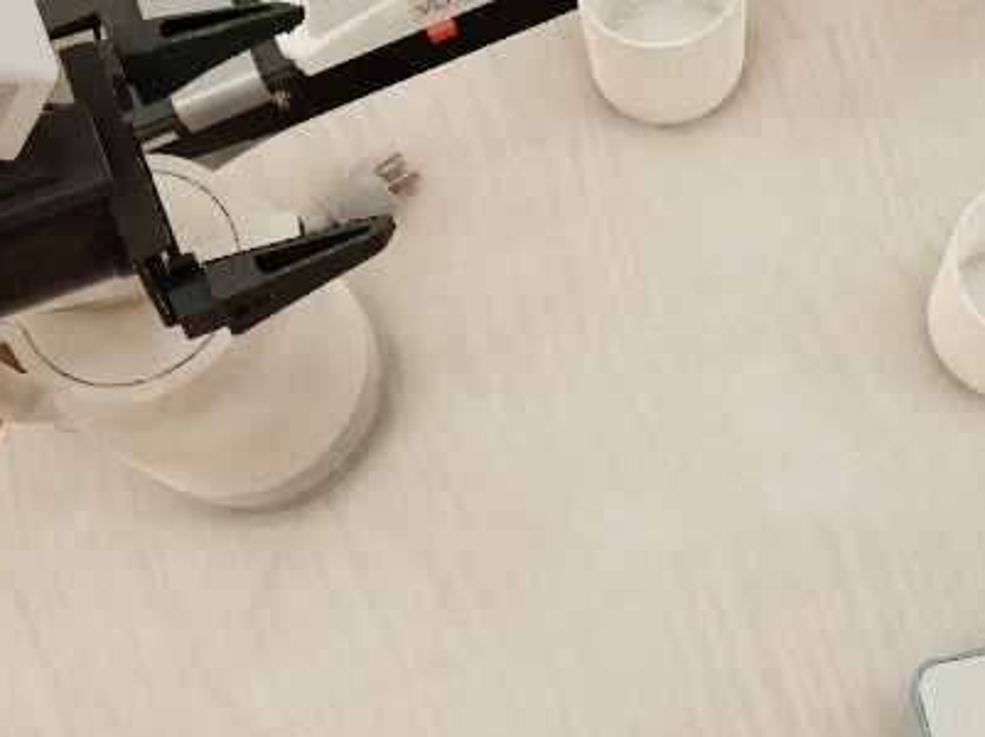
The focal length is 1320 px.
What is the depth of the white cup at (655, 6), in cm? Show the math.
True span ~ 8.8 cm
Opposite edges: (579, 6), (746, 6)
Span in pixels = 746 - 579 = 167 px
Depth = focal length * true span / span in pixels = 1320 * 8.8 / 167 = 69.6 cm
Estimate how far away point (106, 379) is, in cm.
56.2
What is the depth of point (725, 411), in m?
0.713
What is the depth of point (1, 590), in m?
0.729
